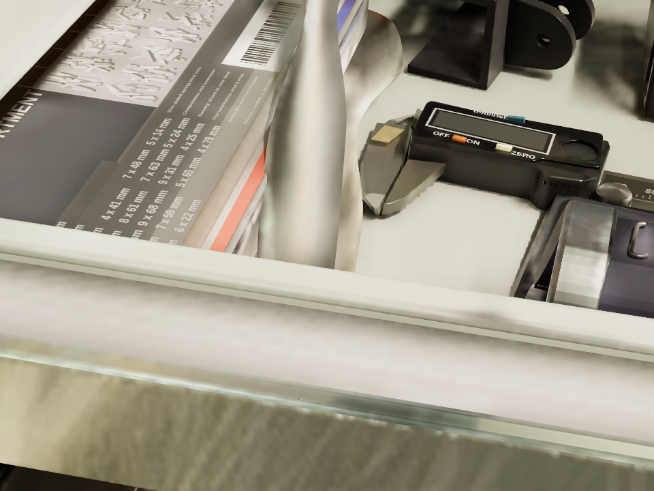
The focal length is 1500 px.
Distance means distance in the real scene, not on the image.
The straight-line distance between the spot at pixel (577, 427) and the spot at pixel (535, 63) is 249 mm.
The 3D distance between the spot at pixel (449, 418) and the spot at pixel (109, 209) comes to 121 mm.
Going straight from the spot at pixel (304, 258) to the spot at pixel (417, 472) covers 78 mm.
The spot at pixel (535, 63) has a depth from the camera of 550 mm.
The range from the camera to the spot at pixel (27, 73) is 454 mm.
